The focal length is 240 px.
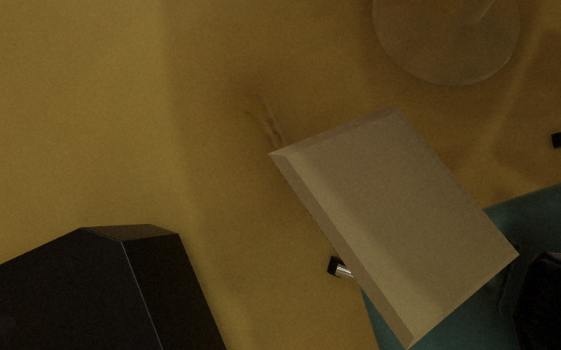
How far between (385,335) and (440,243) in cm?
30.0

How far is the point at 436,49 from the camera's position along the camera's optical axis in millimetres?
713

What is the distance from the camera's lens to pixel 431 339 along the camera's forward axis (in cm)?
32.4

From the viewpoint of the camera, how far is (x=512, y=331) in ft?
1.005

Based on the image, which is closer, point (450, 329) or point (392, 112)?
point (392, 112)

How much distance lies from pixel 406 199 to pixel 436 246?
0.033 metres

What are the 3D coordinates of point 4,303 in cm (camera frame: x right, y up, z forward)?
(-49.0, -24.2, 55.5)

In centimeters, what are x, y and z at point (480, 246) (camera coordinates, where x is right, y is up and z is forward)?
(12.5, -4.4, 12.7)

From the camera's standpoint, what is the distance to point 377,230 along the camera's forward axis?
0.138 m

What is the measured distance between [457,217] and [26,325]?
0.738 metres

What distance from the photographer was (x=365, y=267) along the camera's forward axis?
0.135 m

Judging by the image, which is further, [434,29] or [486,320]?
[434,29]

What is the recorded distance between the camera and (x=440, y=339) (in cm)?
32.2

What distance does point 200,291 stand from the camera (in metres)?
0.700

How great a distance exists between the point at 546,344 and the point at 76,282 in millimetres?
760

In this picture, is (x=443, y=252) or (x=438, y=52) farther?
(x=438, y=52)

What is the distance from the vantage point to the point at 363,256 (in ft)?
0.448
